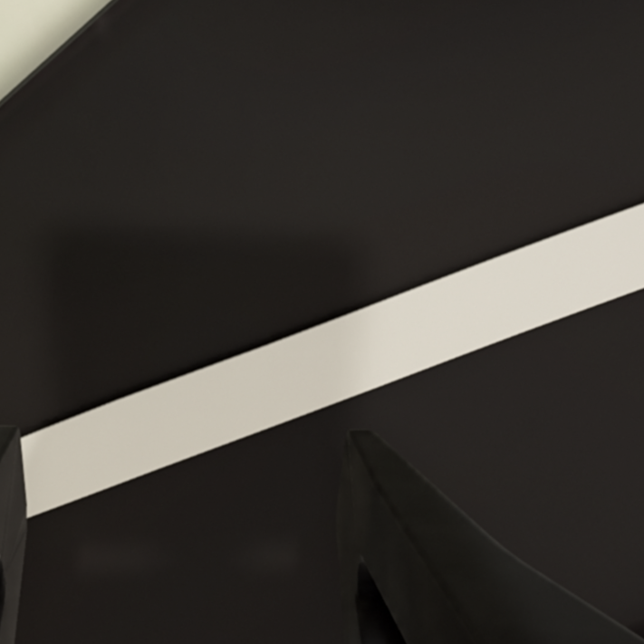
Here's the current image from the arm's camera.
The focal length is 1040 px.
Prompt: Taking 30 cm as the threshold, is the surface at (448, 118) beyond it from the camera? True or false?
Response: false

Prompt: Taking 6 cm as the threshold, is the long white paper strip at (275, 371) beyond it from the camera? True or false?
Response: true

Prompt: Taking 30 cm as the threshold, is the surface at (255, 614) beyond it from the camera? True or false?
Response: false

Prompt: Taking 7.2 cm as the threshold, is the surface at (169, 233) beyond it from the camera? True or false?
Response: true

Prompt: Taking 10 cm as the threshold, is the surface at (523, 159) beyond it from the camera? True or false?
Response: true

